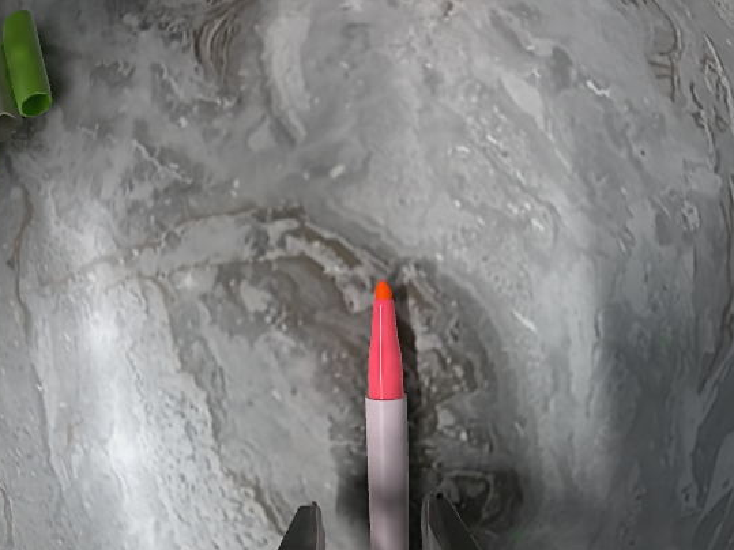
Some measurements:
- From the camera, how far is the spot at pixel column 530, row 18?
A. 25.4 cm B. 37.9 cm C. 17.1 cm D. 11.5 cm
- D
- How far into the scene is the spot at pixel column 411, row 505, counting from the camera?
A. 4.9 cm B. 10.6 cm C. 22.9 cm D. 49.7 cm
- B
- What is the distance between the camera and the spot at pixel column 556, row 342?
A. 10.9 cm B. 7.3 cm
- A
- Where along the depth axis is the white pen near column 381, row 504, counting from the camera?
A. 19.7 cm B. 9.6 cm
- B
- Need depth of the spot at pixel column 115, row 312 from the camera.
A. 6.0 cm B. 3.4 cm C. 10.6 cm D. 1.9 cm
- C
